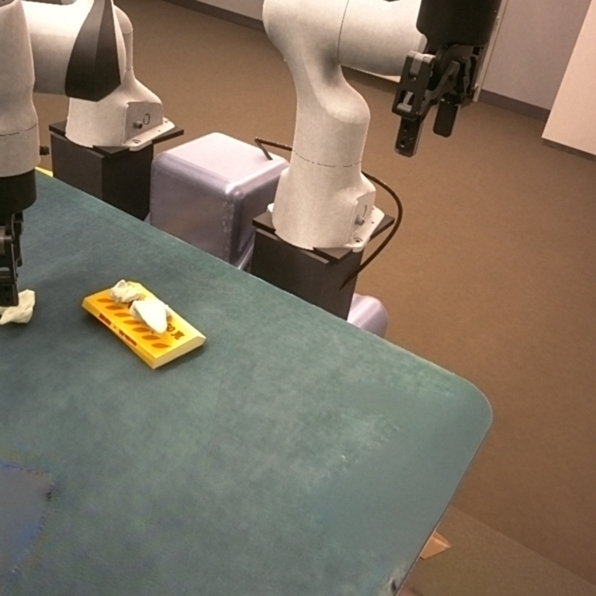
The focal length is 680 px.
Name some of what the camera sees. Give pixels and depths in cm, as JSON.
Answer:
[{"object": "small white paper scrap", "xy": [126, 294], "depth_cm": 86.8}]

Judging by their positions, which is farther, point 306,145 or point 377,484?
point 306,145

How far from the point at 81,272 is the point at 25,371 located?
21.3 cm

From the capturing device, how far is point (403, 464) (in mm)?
751

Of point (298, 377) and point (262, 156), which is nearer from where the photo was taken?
point (298, 377)

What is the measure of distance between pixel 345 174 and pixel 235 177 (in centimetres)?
25.0

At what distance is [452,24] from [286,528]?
0.503 m

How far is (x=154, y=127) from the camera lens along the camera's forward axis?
1.389m

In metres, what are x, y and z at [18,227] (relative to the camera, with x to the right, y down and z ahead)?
(-0.317, -0.080, 0.773)

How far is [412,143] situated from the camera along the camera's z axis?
69.3 centimetres

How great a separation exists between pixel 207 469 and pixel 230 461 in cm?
2.7

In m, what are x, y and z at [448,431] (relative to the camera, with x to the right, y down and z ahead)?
(0.178, 0.158, 0.805)

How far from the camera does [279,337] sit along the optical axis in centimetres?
90.5

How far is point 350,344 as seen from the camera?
916 mm

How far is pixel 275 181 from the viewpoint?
1.283 m

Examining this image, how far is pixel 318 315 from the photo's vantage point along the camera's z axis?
0.959 meters

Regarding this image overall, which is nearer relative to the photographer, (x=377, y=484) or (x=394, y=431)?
(x=377, y=484)

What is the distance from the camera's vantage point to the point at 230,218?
3.988 ft
